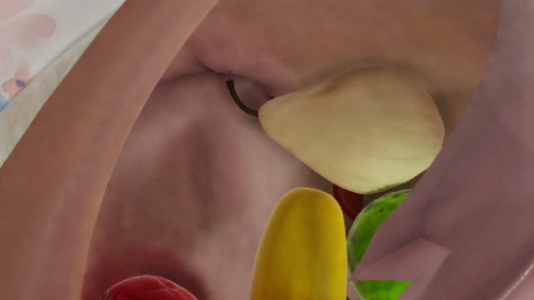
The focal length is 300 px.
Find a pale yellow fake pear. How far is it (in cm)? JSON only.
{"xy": [374, 103], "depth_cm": 12.2}
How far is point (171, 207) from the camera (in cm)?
14.3
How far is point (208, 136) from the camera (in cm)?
16.6
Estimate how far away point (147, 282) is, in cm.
11.6
